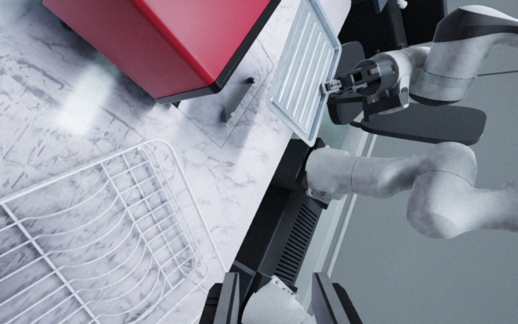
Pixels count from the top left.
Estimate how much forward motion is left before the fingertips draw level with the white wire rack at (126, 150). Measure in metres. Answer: approx. 0.193 metres
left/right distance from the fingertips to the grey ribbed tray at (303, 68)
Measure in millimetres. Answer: right: 67 millimetres
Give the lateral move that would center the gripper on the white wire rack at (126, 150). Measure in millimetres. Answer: left: 177 millimetres
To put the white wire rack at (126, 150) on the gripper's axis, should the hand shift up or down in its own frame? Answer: up
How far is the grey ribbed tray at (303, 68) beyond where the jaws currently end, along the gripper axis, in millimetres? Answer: approx. 319 millimetres
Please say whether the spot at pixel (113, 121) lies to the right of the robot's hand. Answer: no
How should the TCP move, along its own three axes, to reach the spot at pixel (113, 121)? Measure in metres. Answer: left: 0.238 metres, then up: 0.084 metres, then forward: 0.272 metres
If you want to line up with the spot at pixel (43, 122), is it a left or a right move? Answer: left
